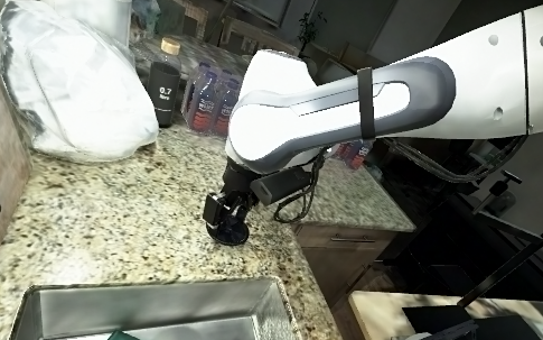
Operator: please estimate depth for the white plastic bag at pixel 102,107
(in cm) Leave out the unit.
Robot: 59.7
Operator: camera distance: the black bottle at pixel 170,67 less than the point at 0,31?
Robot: no
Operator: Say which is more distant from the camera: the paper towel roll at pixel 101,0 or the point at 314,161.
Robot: paper towel roll at pixel 101,0
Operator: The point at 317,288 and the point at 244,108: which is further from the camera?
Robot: point at 317,288
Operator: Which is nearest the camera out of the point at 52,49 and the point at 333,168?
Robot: point at 52,49
